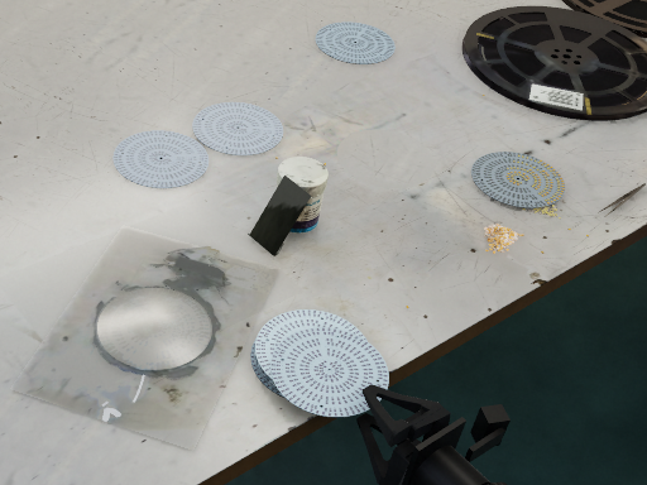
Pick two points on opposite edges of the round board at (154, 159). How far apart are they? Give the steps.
True size ≈ 12.7 cm
Endpoints: (113, 159), (208, 159)
Size in pixels = 208 − 113 = 95 px
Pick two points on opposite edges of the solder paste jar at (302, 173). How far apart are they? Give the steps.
True size ≈ 6.3 cm
Endpoints: (279, 165), (327, 183)
Size in pixels = √((327 − 279)² + (183 − 165)²) = 51 px
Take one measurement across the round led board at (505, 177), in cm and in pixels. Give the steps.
True size ≈ 12.7 cm
Endpoints: (471, 170), (564, 189)
Size in pixels = √((564 − 471)² + (189 − 170)²) = 95 px
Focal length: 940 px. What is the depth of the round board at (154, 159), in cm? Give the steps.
Depth = focal length × true size ÷ size in pixels = 940 × 12.7 ÷ 95 = 125.7 cm
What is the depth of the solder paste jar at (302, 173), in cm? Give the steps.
Depth = focal length × true size ÷ size in pixels = 940 × 6.3 ÷ 51 = 116.1 cm
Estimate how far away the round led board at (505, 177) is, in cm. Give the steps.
Depth = focal length × true size ÷ size in pixels = 940 × 12.7 ÷ 95 = 125.7 cm
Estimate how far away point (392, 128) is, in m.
1.36
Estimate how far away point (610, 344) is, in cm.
224.5
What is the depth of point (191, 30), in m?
1.50
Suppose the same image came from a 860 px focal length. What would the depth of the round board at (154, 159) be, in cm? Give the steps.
Depth = focal length × true size ÷ size in pixels = 860 × 12.7 ÷ 95 = 115.0 cm
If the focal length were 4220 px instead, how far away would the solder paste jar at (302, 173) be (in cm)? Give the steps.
Depth = focal length × true size ÷ size in pixels = 4220 × 6.3 ÷ 51 = 521.3 cm
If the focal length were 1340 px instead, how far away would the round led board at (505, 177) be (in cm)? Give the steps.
Depth = focal length × true size ÷ size in pixels = 1340 × 12.7 ÷ 95 = 179.1 cm
